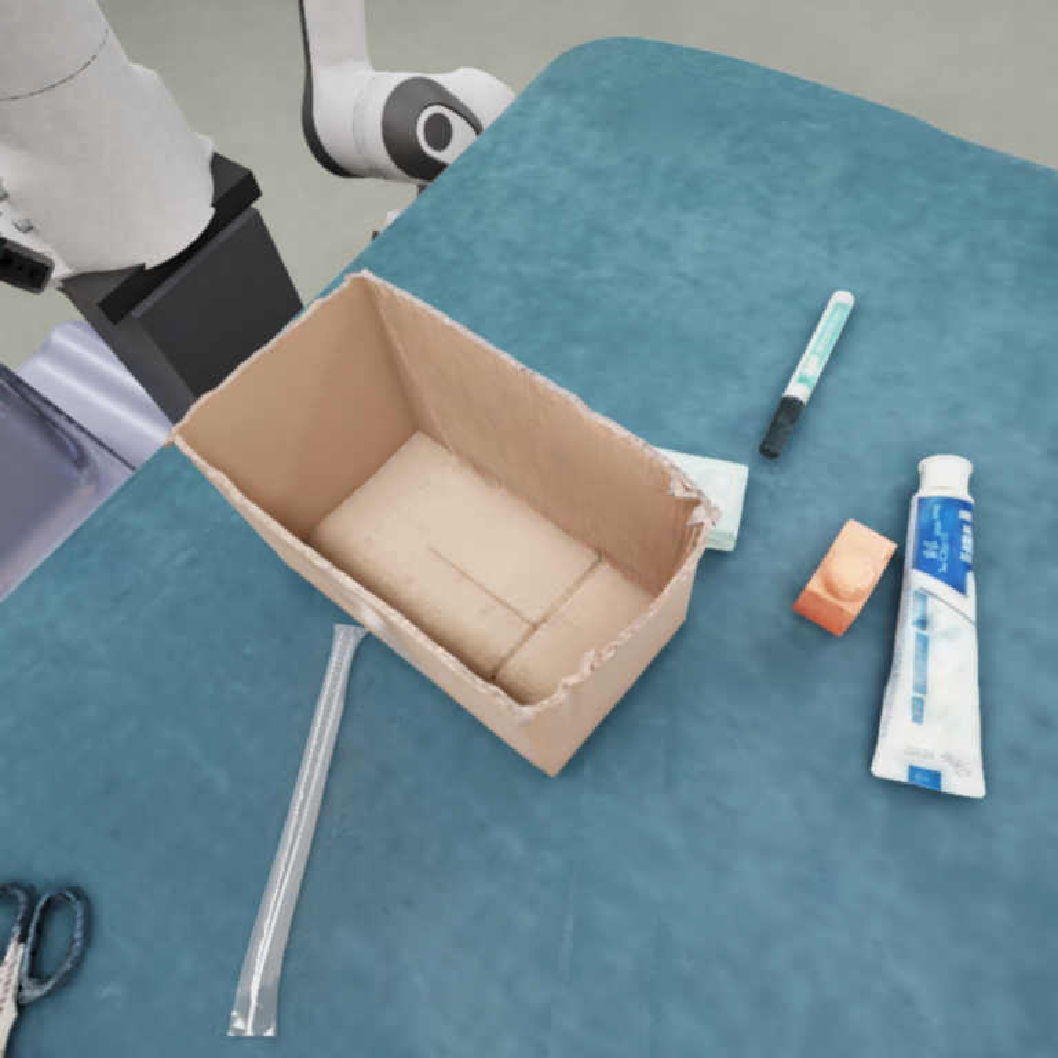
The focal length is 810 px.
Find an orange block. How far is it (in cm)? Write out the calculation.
Pixel: (849, 571)
Edges: (817, 623), (874, 531)
Size in pixels = sqrt((874 - 817)^2 + (623 - 531)^2) = 108 px
Physical size ≈ 6.4 cm
Depth = focal length * physical size / size in pixels = 810 * 6.4 / 108 = 48.0 cm
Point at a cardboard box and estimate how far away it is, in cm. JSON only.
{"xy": [385, 482], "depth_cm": 54.4}
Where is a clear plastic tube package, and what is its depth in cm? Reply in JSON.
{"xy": [258, 992], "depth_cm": 40.9}
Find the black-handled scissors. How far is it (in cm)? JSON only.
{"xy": [10, 965], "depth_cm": 42.6}
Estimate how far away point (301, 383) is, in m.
0.442
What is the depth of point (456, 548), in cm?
51.8
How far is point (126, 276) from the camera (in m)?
0.629
